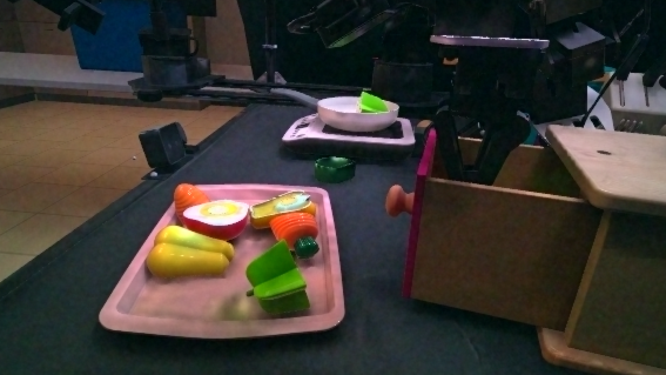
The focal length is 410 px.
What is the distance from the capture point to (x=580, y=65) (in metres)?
0.348

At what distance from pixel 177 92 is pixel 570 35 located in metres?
0.774

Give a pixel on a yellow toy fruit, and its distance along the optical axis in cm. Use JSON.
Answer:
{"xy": [192, 249], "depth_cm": 29.7}

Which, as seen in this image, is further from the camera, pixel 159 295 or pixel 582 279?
pixel 159 295

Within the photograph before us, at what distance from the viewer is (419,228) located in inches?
9.93

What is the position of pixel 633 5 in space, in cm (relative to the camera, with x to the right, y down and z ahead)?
(59.7, -36.2, 83.1)

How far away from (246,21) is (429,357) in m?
0.994

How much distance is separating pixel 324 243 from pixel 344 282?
1.84 inches

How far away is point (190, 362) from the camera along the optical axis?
0.746 ft

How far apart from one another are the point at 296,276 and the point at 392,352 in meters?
0.073

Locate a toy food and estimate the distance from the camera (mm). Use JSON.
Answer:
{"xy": [297, 223], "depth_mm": 318}

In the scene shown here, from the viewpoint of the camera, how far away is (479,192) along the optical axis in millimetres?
234

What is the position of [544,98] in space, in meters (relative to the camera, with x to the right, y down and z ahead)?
(0.199, -0.084, 0.392)

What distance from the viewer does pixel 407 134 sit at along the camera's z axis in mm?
575

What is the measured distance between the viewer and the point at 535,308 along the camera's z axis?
0.249m

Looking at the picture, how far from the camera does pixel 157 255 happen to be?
28.8 centimetres

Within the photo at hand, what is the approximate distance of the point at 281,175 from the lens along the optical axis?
50.0cm

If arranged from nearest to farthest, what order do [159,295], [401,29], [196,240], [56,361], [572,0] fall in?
[56,361], [159,295], [196,240], [572,0], [401,29]

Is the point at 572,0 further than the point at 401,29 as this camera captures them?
No

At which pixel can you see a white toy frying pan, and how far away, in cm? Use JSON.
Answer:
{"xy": [343, 107], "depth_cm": 64.7}
